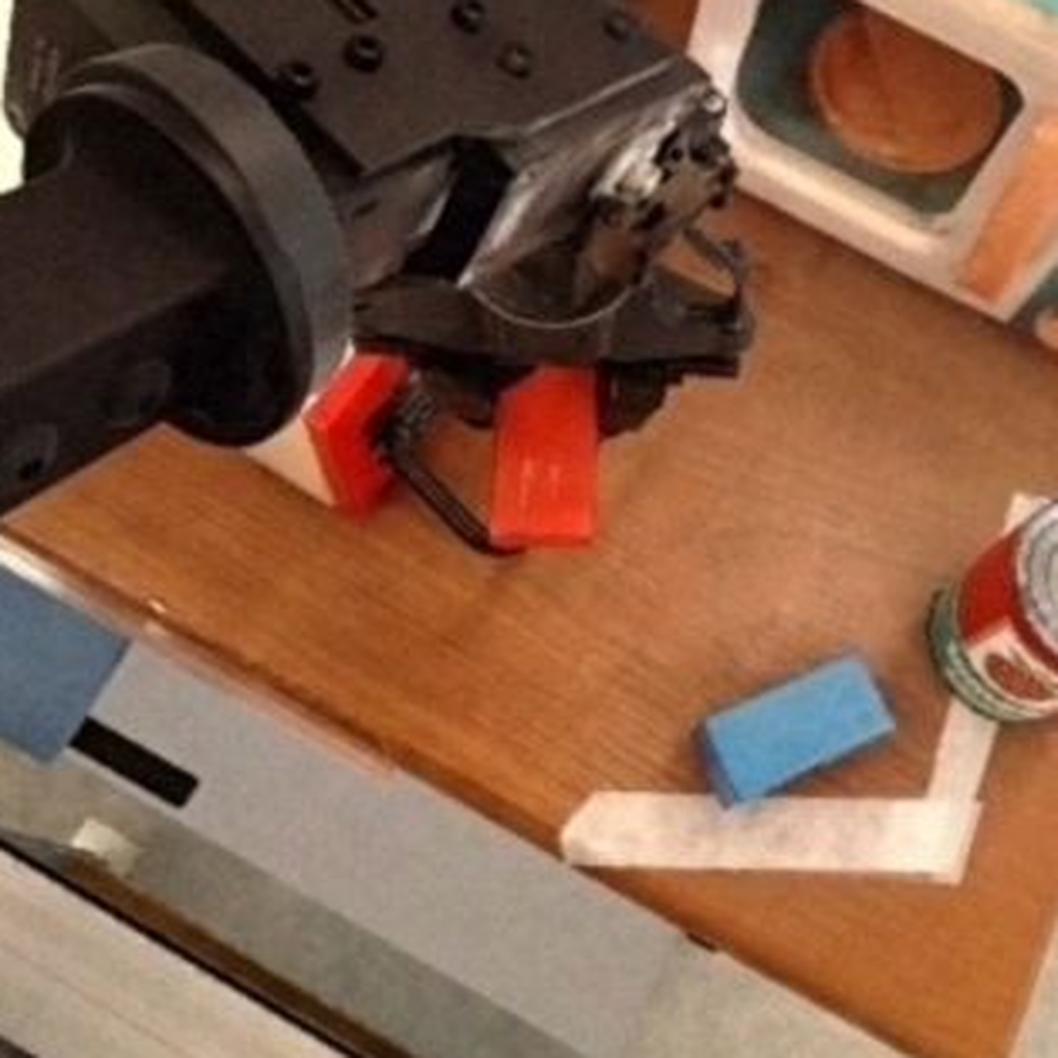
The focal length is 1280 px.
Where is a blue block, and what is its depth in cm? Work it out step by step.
Position in the image: (850, 704)
Opposite edges: (706, 768), (878, 687)
Size in pixels = √((878 - 706)² + (768 - 687)²) = 190 px
True size ≈ 6.3 cm
Depth = focal length · true size / size in pixels = 1280 · 6.3 / 190 = 42.4 cm
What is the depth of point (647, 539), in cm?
46.3
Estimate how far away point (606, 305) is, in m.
0.263
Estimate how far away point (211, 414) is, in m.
0.156
